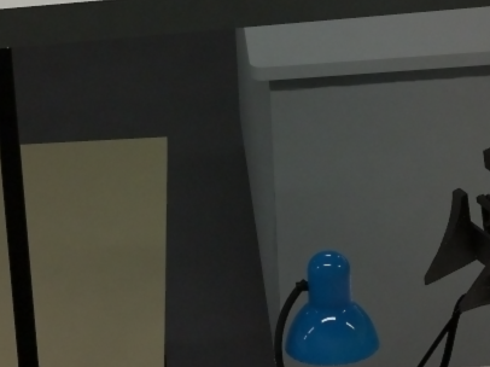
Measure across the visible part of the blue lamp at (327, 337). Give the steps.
True size ~ 12.6 cm
Opposite edges: (274, 355), (372, 322)
Size in pixels = sqrt((372 - 274)**2 + (355 - 322)**2) = 103 px
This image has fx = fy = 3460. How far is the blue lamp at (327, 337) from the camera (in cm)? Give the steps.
Distance = focal length * true size / size in pixels = 3460 * 12.6 / 103 = 423.3 cm
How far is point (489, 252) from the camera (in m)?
4.276
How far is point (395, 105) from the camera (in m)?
5.479
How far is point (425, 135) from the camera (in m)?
5.507
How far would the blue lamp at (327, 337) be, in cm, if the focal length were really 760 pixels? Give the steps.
Distance = focal length * true size / size in pixels = 760 * 12.6 / 103 = 93.0 cm
